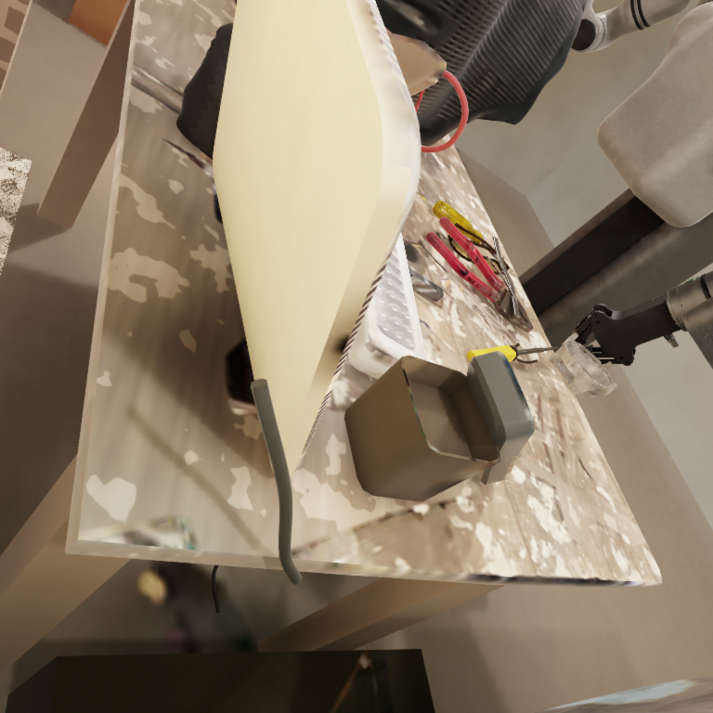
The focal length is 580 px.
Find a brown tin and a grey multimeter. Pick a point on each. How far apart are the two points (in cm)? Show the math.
Brown tin: pixel (415, 443), depth ≈ 42.7 cm
Grey multimeter: pixel (503, 408), depth ≈ 45.7 cm
Difference across the image ≈ 7.7 cm
Depth difference = 45.7 - 42.7 = 3.0 cm
Distance = √(difference across the image² + depth difference²) = √(7.7² + 3.0²) = 8.3 cm
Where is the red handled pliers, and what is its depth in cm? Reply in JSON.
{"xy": [506, 310], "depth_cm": 85.5}
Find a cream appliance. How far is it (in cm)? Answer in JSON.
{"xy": [348, 205], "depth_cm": 22.3}
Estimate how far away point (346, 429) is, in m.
0.498
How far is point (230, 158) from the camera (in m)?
0.511
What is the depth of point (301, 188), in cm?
29.9
